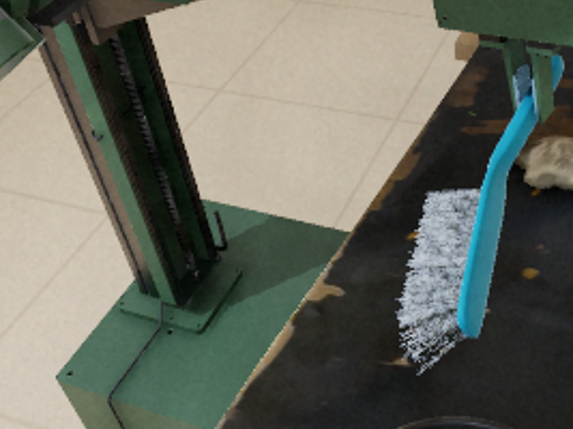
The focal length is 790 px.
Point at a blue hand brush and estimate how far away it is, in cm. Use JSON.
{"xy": [475, 232], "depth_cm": 65.2}
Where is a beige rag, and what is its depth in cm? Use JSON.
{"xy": [552, 159], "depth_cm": 98.4}
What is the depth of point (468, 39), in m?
1.318
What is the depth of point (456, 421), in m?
0.531
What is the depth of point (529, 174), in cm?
98.4
